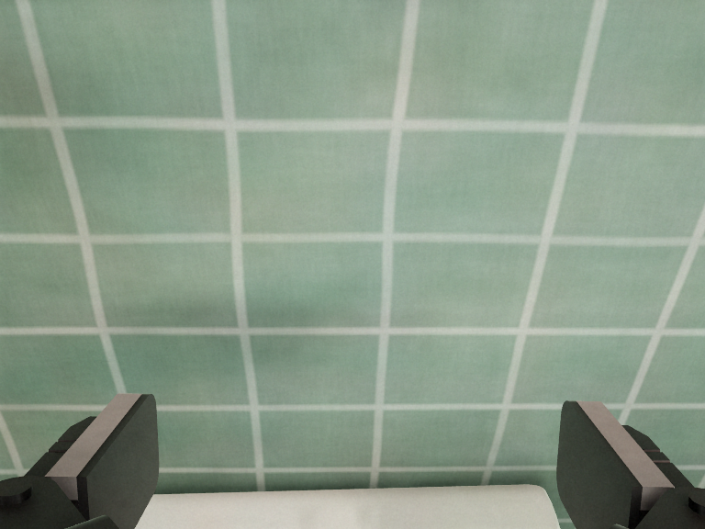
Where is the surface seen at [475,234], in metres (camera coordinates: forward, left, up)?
(0.212, -0.038, 0.009)

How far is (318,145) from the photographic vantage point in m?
0.191

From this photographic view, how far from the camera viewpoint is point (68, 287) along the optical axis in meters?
0.220

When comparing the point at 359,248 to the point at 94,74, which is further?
the point at 359,248

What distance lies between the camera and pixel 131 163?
193 mm

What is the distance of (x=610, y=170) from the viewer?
199 mm

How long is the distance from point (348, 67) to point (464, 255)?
2.82 inches

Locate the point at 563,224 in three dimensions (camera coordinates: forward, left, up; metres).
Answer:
(0.210, -0.064, 0.012)

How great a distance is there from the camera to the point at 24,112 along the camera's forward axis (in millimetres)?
183

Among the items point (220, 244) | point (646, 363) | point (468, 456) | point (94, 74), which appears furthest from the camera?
point (468, 456)

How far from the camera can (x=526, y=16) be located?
6.73 inches

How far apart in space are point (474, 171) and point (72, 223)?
0.391 ft

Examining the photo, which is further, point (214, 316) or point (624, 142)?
point (214, 316)

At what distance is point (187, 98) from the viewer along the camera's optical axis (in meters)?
0.182

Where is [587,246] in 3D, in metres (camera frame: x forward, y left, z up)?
(0.215, -0.073, 0.006)

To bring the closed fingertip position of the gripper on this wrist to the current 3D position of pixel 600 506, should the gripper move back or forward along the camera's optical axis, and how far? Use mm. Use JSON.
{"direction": "back", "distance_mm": 31}

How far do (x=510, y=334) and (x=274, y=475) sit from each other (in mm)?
116

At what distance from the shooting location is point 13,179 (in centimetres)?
19.5

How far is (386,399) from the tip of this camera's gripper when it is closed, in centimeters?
10.7

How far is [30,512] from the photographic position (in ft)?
0.316

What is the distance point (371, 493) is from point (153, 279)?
0.434 feet

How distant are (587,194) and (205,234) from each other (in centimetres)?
11.5

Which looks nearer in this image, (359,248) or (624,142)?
(624,142)

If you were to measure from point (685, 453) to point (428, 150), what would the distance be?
0.597 feet

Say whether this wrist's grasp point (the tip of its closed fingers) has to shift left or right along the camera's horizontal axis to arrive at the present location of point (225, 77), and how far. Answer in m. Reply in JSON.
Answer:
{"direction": "left", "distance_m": 0.034}

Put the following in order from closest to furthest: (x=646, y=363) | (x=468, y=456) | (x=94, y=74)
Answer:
(x=94, y=74), (x=646, y=363), (x=468, y=456)

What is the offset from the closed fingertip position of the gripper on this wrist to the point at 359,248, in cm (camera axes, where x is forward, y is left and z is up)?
(6.2, -0.1, 4.1)
